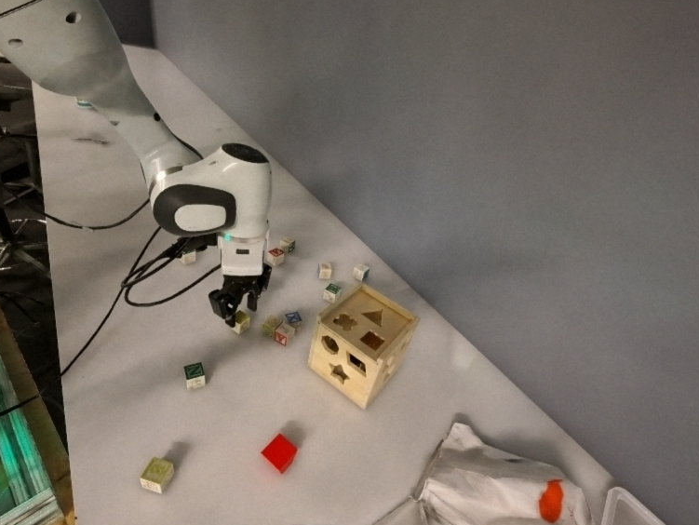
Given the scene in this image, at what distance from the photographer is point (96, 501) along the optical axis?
0.482 metres

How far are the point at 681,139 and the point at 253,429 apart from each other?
756 mm

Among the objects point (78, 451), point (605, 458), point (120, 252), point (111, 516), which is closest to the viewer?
point (111, 516)

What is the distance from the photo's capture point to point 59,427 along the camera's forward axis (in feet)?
4.937

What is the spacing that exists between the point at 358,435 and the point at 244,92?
1.512m

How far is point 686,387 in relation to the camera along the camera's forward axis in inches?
21.33

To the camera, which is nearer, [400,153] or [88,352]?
[88,352]

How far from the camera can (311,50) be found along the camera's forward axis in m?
1.126

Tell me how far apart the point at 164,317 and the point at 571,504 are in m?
0.774

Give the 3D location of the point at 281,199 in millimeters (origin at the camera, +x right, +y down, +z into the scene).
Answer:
(-233, -215, 1237)

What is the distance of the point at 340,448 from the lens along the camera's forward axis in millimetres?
602

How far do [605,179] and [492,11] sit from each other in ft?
1.182

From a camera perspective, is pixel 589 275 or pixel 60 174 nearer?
pixel 589 275

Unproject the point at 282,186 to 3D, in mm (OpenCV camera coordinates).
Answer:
(-244, -276, 1316)

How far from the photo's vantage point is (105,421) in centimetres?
56.4

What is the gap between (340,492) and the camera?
548 millimetres

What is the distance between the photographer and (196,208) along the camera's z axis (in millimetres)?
503
